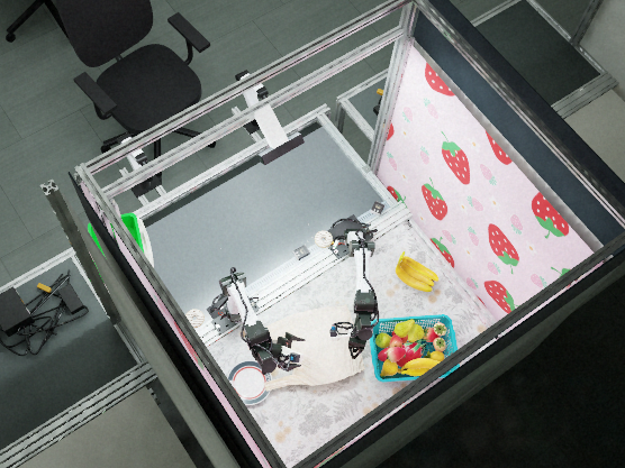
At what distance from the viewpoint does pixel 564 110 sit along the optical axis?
13.065ft

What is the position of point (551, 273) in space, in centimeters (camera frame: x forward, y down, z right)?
(292.7, 14.0, 85.1)

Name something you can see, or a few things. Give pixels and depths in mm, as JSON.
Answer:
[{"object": "red fake dragon fruit", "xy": [413, 350], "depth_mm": 3336}]

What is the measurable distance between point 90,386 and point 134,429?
0.255 metres

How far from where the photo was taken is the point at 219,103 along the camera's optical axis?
8.301 ft

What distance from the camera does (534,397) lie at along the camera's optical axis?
163.43 inches

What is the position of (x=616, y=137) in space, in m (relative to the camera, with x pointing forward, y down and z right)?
(3.932, -0.463, 1.457)

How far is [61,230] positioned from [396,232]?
188.2 cm

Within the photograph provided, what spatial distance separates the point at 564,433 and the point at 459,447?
539 mm

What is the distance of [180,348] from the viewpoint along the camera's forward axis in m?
2.195

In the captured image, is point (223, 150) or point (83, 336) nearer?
point (83, 336)

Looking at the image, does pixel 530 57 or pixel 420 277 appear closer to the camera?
pixel 420 277

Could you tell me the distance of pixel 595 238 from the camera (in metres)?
2.671

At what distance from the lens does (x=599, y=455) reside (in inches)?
159.37

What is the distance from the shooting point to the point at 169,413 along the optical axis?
4.017 meters

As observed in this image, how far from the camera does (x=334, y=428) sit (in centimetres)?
327.5

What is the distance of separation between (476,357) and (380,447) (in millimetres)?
618

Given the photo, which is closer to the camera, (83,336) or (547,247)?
(547,247)
